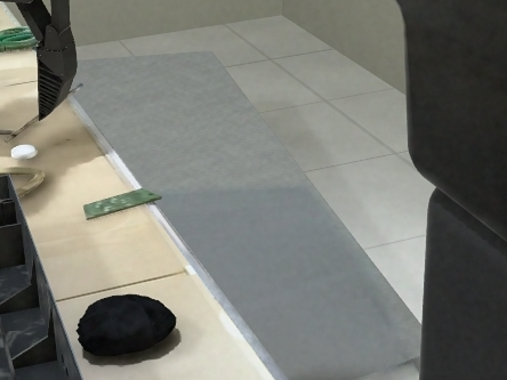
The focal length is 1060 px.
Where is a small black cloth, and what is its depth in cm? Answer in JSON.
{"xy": [133, 320], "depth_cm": 61.4}
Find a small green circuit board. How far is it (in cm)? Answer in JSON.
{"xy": [109, 203], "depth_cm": 79.2}
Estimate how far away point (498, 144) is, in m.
0.677
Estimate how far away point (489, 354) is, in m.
0.748
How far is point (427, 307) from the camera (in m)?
0.823
